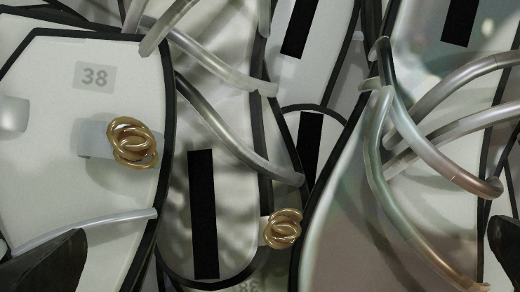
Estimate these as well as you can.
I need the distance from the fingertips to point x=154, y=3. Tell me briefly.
About 0.202 m from point x=154, y=3.

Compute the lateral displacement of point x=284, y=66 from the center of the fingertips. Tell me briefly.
0.016 m right.

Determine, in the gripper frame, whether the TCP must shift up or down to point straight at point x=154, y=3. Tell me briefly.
The gripper should go up.

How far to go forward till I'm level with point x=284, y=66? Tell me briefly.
Something like 0.216 m.

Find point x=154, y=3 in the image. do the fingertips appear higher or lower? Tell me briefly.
In the image, the fingertips appear lower than point x=154, y=3.

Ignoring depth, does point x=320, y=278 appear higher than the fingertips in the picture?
No.

